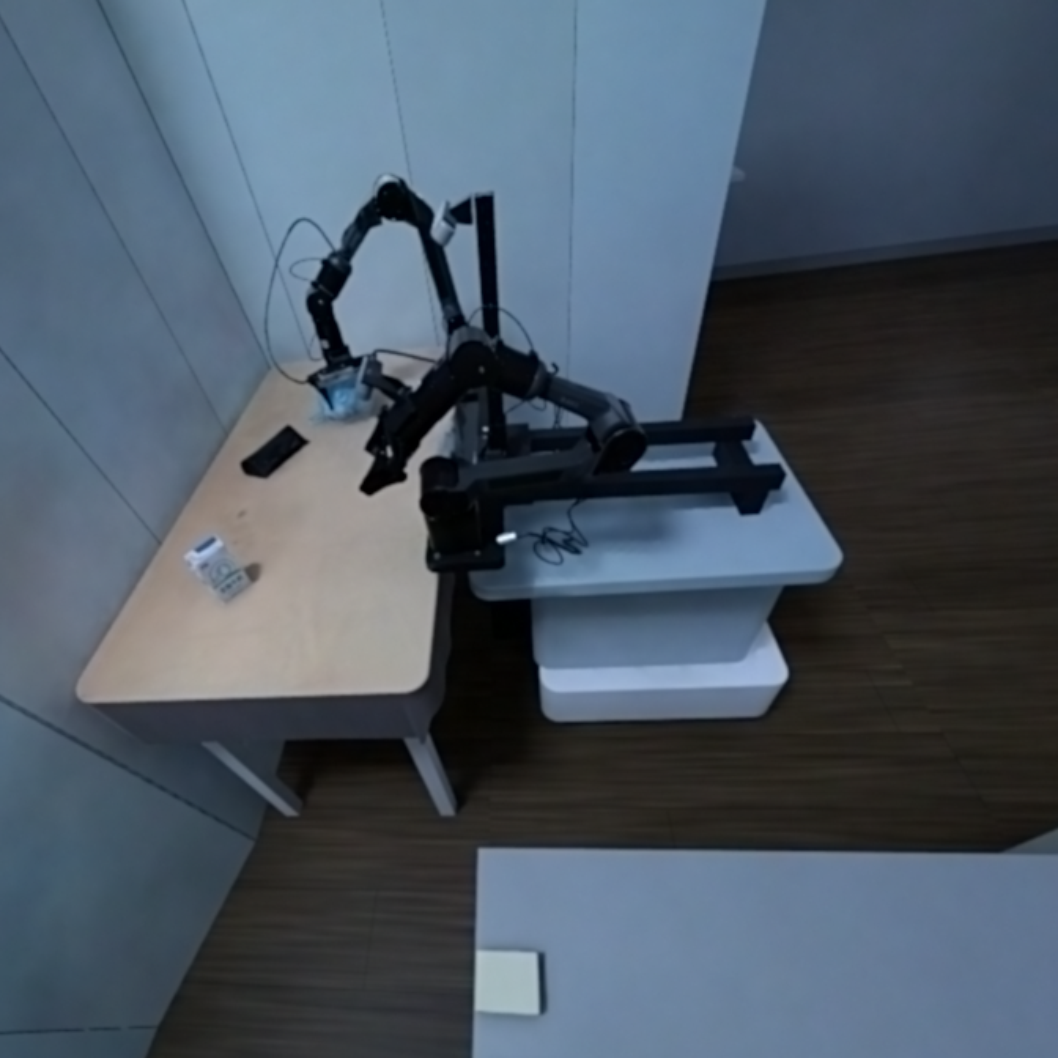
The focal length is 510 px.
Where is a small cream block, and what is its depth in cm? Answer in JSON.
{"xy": [495, 978], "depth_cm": 51.6}
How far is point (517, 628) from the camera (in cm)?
146.4
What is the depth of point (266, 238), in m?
1.374
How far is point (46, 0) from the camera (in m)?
0.900
